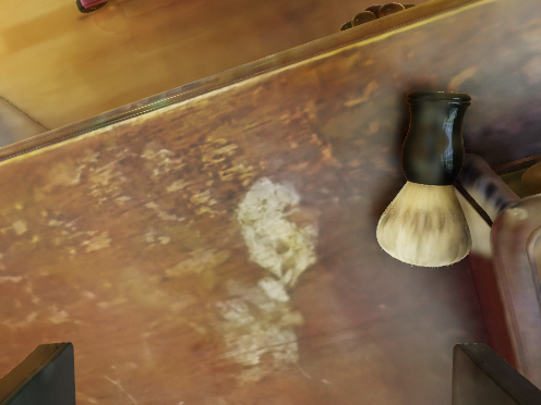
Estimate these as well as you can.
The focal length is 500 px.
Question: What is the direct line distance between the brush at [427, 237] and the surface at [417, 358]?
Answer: 12.4 cm

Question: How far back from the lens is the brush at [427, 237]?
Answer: 28.5 cm

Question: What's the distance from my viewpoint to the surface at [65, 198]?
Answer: 36.2 cm

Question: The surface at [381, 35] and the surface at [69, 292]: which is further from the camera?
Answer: The surface at [69, 292]

